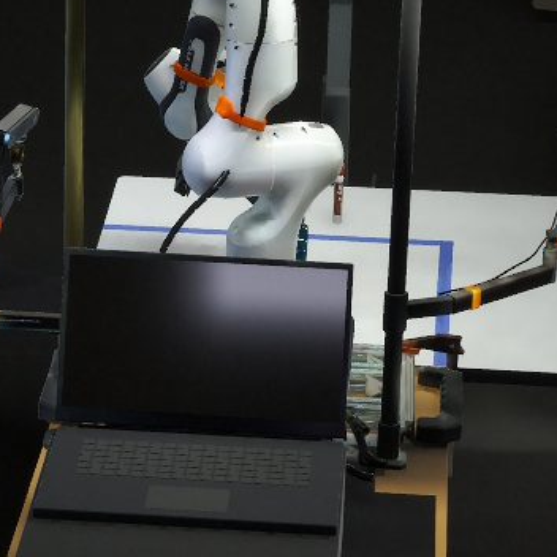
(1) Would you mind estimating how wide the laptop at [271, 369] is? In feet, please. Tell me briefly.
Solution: roughly 1.3 feet
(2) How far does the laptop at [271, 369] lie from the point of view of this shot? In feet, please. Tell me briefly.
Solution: 12.5 feet.
